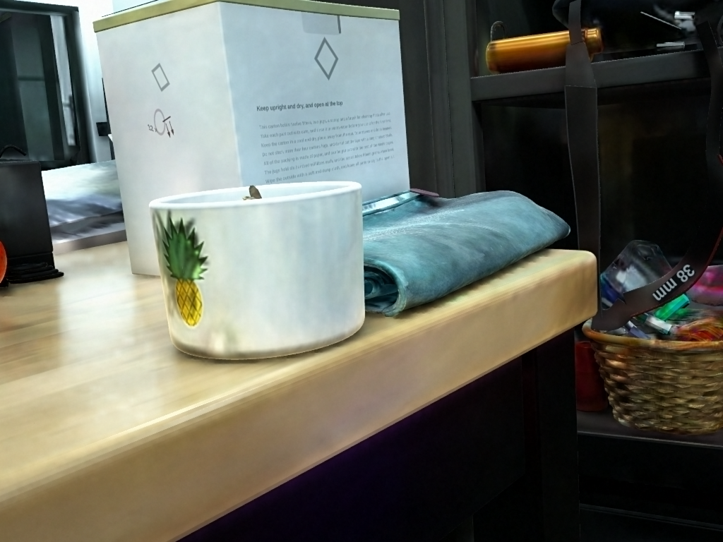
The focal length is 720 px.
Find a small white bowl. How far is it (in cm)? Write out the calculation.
Pixel: (234, 289)
Edge pixels: (161, 281), (363, 262)
Size in pixels = √((363 - 161)² + (281 - 262)²) = 203 px
True size ≈ 7.4 cm
Depth = focal length × true size / size in pixels = 720 × 7.4 / 203 = 26.2 cm
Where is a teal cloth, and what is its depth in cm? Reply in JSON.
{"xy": [412, 244], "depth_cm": 33.1}
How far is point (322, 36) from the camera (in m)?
0.419
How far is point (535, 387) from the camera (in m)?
0.391
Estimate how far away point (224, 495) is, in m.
0.219
